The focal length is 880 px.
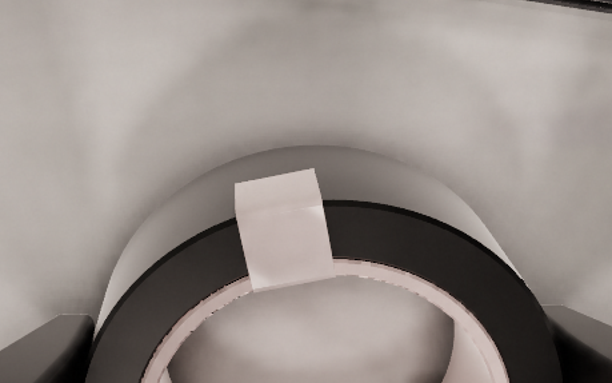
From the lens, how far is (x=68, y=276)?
0.362 feet

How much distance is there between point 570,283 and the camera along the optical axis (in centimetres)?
11.8

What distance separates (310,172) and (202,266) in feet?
0.05

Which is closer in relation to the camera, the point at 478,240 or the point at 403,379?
the point at 478,240

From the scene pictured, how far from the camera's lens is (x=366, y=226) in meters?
0.09

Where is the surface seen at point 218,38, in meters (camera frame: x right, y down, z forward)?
(-0.010, -0.018, 0.103)

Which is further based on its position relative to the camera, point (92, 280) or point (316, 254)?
point (92, 280)

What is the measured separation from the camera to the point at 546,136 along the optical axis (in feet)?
0.36

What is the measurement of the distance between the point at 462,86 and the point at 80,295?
0.178 ft

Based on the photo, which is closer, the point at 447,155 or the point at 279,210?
the point at 279,210

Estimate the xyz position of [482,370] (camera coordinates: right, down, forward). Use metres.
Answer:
(0.020, 0.021, 0.102)

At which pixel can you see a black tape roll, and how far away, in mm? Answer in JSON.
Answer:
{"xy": [242, 211], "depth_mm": 87}

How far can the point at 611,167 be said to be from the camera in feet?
0.37

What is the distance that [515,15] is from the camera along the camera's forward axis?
0.10 m

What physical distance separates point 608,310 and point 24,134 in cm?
7.9

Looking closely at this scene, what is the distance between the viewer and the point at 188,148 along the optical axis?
10.6 cm

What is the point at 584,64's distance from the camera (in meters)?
0.11

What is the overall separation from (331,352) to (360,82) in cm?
3.7
